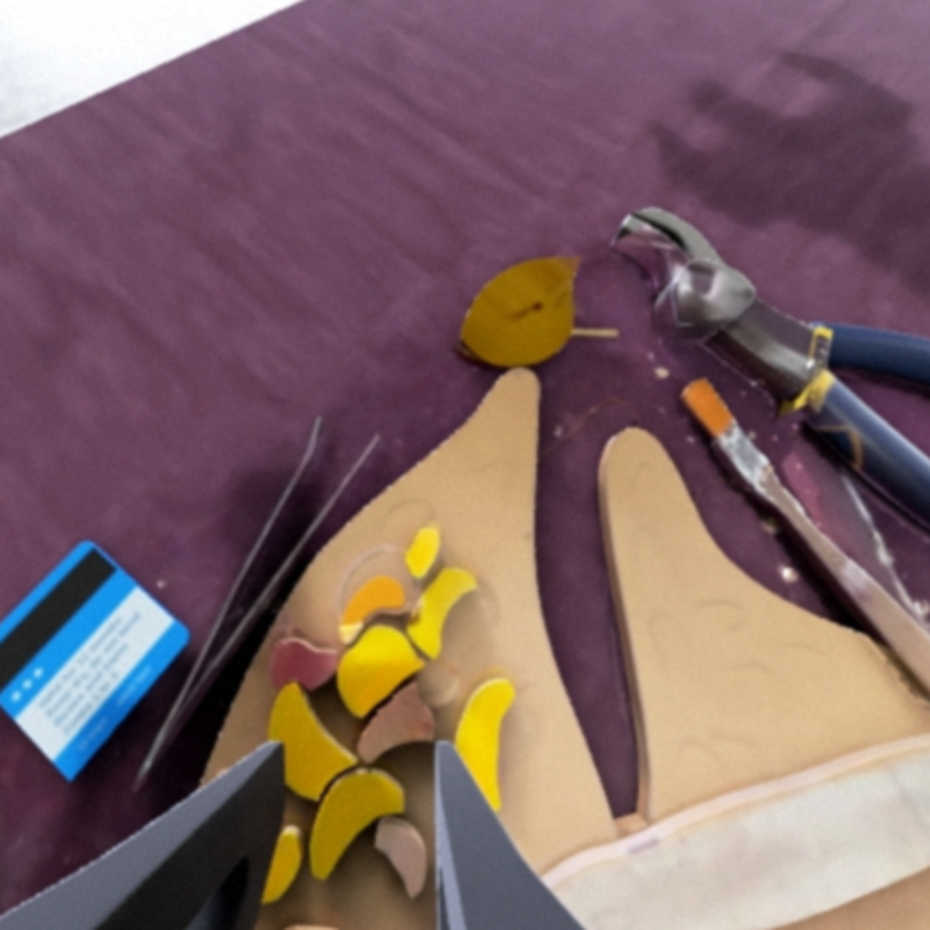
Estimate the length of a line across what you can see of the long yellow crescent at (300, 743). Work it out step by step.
Real span ~ 2.5 cm
Endpoints: (273, 707), (329, 780)
Apparent span = sqrt((329 - 273)**2 + (780 - 707)**2) = 92 px
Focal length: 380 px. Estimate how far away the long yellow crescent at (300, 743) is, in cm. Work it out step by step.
Distance from the camera = focal length * real span / apparent span = 380 * 2.5 / 92 = 10.3 cm
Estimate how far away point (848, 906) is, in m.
0.103
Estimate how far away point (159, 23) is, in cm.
23.9
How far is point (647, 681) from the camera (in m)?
0.120
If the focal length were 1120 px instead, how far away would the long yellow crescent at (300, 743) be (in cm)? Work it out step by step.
Distance from the camera = focal length * real span / apparent span = 1120 * 2.5 / 92 = 30.4 cm
